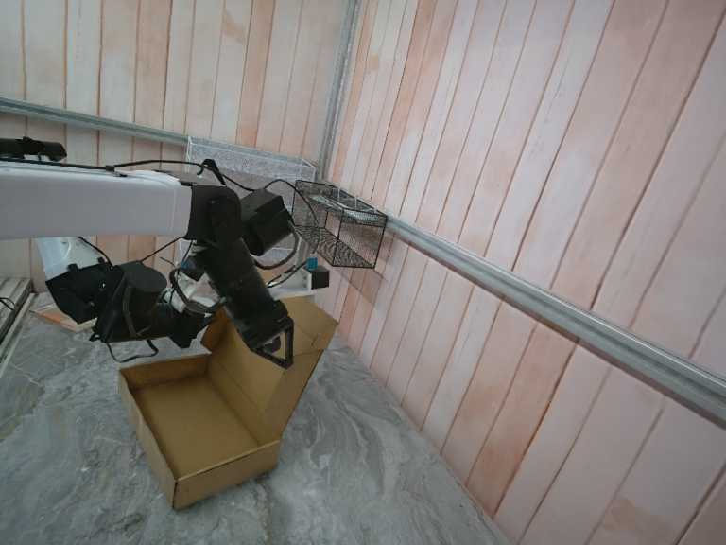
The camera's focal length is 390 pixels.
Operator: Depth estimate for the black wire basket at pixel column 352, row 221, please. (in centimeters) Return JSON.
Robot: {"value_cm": 83}
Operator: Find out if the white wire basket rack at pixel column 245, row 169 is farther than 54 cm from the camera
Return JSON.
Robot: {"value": true}
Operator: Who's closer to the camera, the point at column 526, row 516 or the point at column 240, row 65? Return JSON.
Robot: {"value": "point at column 526, row 516"}
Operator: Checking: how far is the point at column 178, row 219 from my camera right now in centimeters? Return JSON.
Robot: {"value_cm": 38}
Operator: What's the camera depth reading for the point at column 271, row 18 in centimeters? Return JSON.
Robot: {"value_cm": 104}
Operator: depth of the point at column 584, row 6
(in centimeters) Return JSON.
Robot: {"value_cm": 56}
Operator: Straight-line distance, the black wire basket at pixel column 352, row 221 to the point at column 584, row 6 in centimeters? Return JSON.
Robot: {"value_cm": 51}
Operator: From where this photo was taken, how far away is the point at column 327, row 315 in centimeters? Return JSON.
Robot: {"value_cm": 62}
